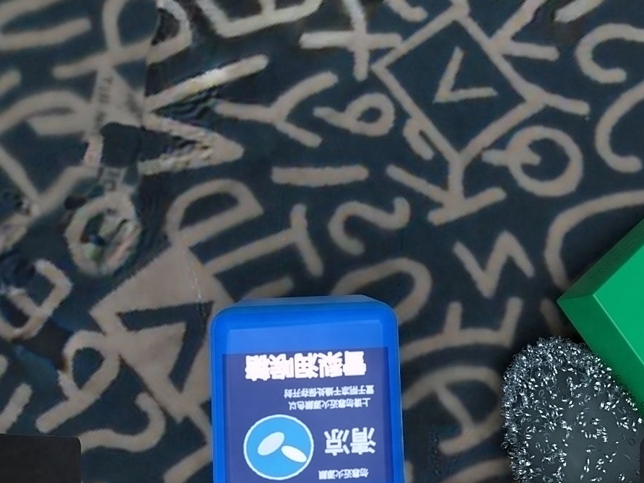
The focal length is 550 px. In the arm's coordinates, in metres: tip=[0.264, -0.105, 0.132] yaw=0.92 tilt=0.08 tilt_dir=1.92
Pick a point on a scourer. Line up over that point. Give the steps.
Scourer: pixel (557, 415)
Going straight down, the gripper lands at: (336, 395)
Offset right in the image ~ 0.075 m
Offset up in the image ~ -0.014 m
Image right, in the arm's axes = (cos(yaw), sin(yaw)) = (cos(0.92), sin(0.92)) = (0.606, 0.796)
Image up, in the arm's axes = (-sin(yaw), cos(yaw)) = (-0.796, 0.606)
Move = offset right * image right + offset up * image up = 0.075 * (0.606, 0.796) + (-0.014) * (-0.796, 0.606) = (0.057, 0.051) m
Goal = tip + move = (0.264, -0.105) + (0.057, 0.051) = (0.321, -0.054) m
Distance to move = sqrt(0.057**2 + 0.051**2) = 0.076 m
Already lined up (within 0.02 m)? 0.076 >= 0.02, so no
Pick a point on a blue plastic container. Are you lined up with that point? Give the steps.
Blue plastic container: pixel (279, 386)
Going straight down, the gripper lands at: (336, 395)
Offset right in the image ~ -0.015 m
Offset up in the image ~ 0.002 m
Image right, in the arm's axes = (cos(yaw), sin(yaw)) = (cos(0.92), sin(0.92)) = (0.606, 0.796)
Image up, in the arm's axes = (-sin(yaw), cos(yaw)) = (-0.796, 0.606)
Move = offset right * image right + offset up * image up = -0.015 * (0.606, 0.796) + 0.002 * (-0.796, 0.606) = (-0.011, -0.011) m
Goal = tip + move = (0.264, -0.105) + (-0.011, -0.011) = (0.253, -0.116) m
Distance to move = sqrt((-0.011)**2 + (-0.011)**2) = 0.016 m
Lined up (within 0.02 m)? 0.016 < 0.02, so yes
